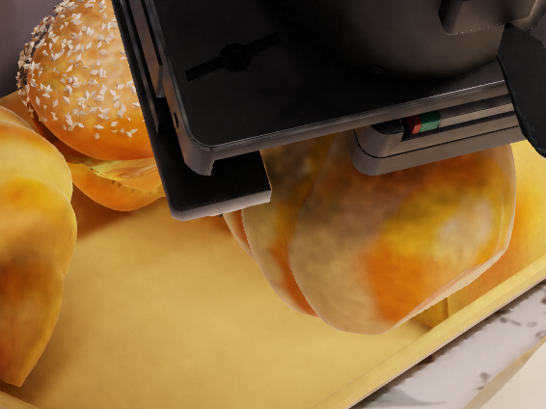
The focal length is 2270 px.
- Pick the nearer of the seeded oval bread near (100, 94) and the spot at pixel (400, 39).
- The spot at pixel (400, 39).
- Looking from the camera, how much further away is the spot at pixel (299, 346) than the spot at pixel (276, 168)?
- 5.4 in.
- Is the spot at pixel (217, 81) or the spot at pixel (458, 371) the nearer one?
- The spot at pixel (217, 81).
- Tell me whether the spot at pixel (119, 100) is closer to the camera than the spot at pixel (407, 128).
- No.
- Taking depth into account, what's the distance between the seeded oval bread near (100, 94) and the spot at pixel (217, 81)?
- 9.5 in.
